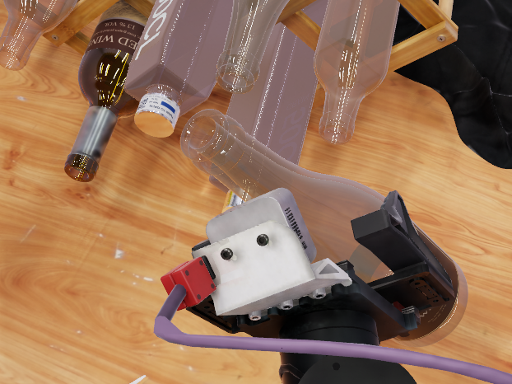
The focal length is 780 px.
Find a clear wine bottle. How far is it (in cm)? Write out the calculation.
Pixel: (243, 34)
Edges: (227, 33), (265, 48)
Size in the image = sqrt((265 - 227)^2 + (48 - 33)^2) = 41 px
True size: about 3.1 cm
Distance = focal length * true size / size in the image = 780 * 3.1 / 41 = 59.0 cm
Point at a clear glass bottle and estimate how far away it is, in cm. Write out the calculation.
Pixel: (356, 65)
Edges: (313, 62), (385, 76)
Size in the image = sqrt((385 - 313)^2 + (76 - 62)^2) = 73 px
True size: about 6.5 cm
Distance = focal length * true size / size in the image = 780 * 6.5 / 73 = 69.5 cm
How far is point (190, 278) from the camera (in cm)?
36.4
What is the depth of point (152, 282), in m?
0.743
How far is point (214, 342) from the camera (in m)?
0.307
